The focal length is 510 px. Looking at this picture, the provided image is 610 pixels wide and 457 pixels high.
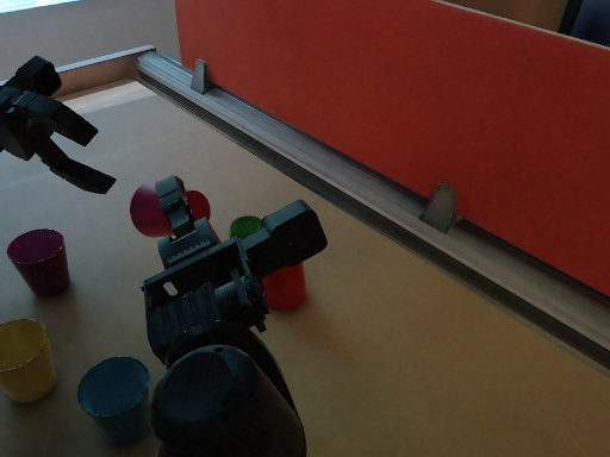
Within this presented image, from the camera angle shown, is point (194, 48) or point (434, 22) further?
point (194, 48)

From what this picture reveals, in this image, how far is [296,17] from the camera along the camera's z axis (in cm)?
91.6

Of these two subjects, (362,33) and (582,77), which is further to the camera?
(362,33)

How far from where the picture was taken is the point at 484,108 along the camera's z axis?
28.47 inches

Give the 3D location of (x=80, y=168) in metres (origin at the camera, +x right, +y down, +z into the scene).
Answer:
(-0.317, -0.085, 0.720)

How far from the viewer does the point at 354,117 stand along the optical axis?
915 millimetres

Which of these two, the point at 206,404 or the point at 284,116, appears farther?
the point at 284,116

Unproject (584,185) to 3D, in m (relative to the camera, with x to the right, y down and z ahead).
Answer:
(0.365, -0.057, 0.665)

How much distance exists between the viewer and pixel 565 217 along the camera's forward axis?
2.306 ft

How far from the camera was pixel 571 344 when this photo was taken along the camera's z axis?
2.433ft

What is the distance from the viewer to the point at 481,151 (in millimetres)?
755

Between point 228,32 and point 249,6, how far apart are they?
103 millimetres

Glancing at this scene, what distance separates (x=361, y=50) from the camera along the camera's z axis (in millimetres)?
839

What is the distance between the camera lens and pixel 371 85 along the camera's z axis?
0.86m

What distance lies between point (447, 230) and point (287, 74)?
0.44 m

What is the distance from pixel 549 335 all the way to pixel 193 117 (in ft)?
2.94

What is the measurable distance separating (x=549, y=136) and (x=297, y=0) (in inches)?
19.39

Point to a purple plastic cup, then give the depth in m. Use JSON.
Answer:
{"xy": [30, 261], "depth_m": 0.774}

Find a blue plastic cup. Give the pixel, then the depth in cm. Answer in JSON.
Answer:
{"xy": [101, 399], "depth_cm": 59.7}
